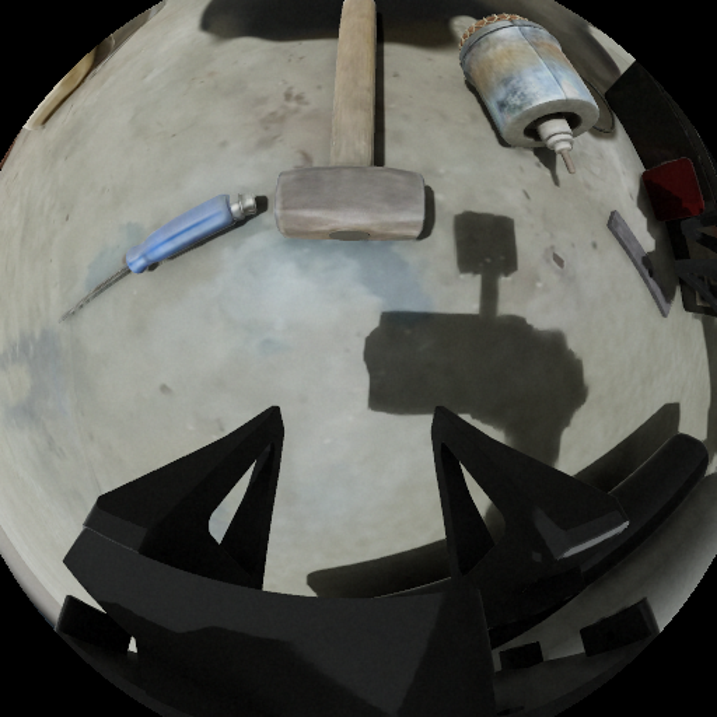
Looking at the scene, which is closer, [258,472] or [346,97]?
[258,472]

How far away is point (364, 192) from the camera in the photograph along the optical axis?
139 millimetres

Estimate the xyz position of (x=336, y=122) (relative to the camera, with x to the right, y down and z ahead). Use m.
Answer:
(-0.014, -0.157, 0.141)

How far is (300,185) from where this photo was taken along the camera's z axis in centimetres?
13.8

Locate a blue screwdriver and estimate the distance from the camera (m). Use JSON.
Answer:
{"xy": [175, 233], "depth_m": 0.155}

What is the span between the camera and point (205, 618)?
0.073ft

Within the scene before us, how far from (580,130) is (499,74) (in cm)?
8.3

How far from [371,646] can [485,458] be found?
51 millimetres

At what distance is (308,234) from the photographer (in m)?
0.159

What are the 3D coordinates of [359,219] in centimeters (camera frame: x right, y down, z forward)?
(0.0, -7.8, 14.4)

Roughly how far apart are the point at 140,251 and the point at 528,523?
258 millimetres

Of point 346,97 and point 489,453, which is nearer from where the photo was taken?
point 489,453

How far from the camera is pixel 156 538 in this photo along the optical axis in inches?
1.23

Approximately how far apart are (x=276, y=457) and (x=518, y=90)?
25.0 centimetres

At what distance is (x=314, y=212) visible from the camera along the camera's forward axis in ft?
0.462

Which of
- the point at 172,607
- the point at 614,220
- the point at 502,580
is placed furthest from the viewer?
the point at 614,220

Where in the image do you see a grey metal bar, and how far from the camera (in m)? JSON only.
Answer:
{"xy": [642, 262], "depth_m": 0.172}

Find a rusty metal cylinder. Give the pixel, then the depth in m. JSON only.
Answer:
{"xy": [532, 112], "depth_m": 0.107}

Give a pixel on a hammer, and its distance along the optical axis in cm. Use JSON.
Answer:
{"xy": [374, 196], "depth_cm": 13.9}

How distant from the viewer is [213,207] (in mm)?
153

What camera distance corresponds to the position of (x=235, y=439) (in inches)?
2.79
